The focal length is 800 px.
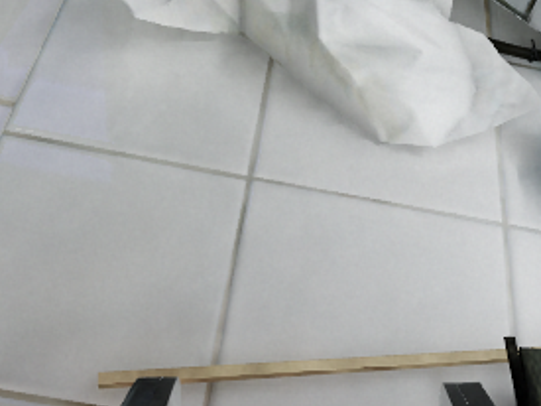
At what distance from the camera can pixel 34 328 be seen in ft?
0.909

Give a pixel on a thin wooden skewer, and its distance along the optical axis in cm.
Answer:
(250,369), 27.4 cm

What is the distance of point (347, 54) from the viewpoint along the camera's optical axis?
0.341 m

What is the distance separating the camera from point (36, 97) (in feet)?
1.138

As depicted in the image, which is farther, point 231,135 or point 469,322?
point 231,135

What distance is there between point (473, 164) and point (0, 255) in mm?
203

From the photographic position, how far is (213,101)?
36.0cm

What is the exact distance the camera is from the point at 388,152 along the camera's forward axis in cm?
35.5

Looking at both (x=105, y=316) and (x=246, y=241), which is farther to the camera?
(x=246, y=241)

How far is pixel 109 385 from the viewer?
264 millimetres

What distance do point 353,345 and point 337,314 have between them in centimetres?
1.4

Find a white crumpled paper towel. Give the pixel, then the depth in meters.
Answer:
(441, 79), 0.369 meters

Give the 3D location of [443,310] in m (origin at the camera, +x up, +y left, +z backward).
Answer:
(-0.041, -0.067, -0.305)

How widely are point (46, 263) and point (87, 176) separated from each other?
0.145 feet

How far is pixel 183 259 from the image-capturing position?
0.304 meters

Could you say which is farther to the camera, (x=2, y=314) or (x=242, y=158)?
(x=242, y=158)

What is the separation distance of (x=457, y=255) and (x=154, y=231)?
0.122 m

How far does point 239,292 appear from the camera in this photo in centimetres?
29.8

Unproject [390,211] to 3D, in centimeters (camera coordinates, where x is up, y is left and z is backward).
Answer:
(-0.4, -5.0, -33.3)
